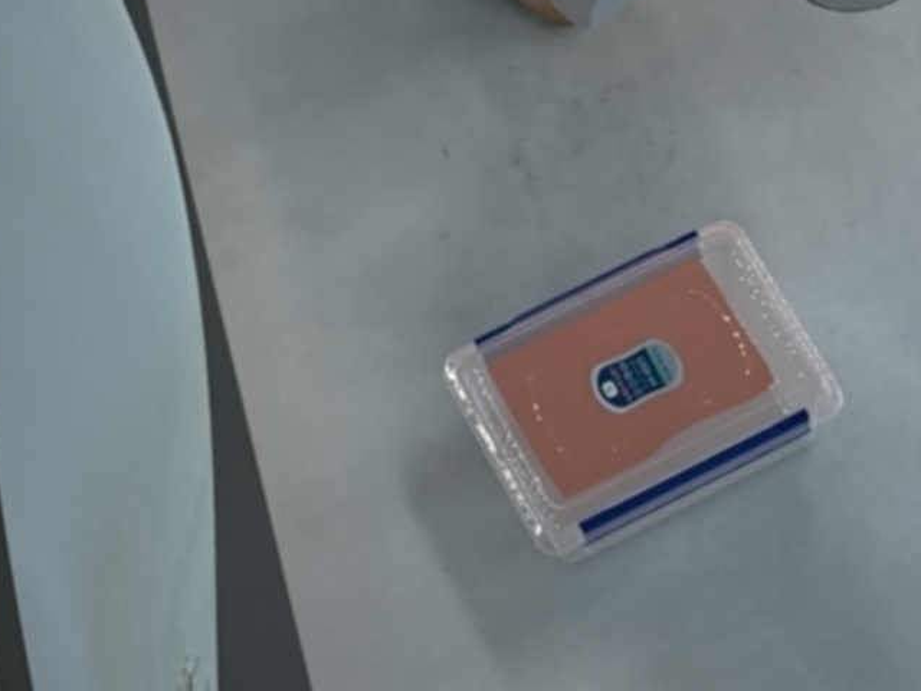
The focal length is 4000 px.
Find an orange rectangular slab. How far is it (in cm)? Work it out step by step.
Location: (750, 364)
Opposite edges: (490, 462), (791, 309)
Apparent size = sqrt((791 - 490)^2 + (462 - 309)^2) = 338 px
Real size ≈ 20.3 cm
Distance = focal length * real size / apparent size = 4000 * 20.3 / 338 = 240.2 cm
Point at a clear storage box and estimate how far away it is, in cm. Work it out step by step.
Location: (643, 520)
Opposite edges: (564, 559), (814, 434)
Apparent size = sqrt((814 - 564)^2 + (559 - 434)^2) = 280 px
Real size ≈ 17.1 cm
Distance = focal length * real size / apparent size = 4000 * 17.1 / 280 = 244.3 cm
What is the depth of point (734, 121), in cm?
256.6
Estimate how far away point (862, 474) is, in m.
2.434
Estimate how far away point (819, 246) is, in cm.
251.6
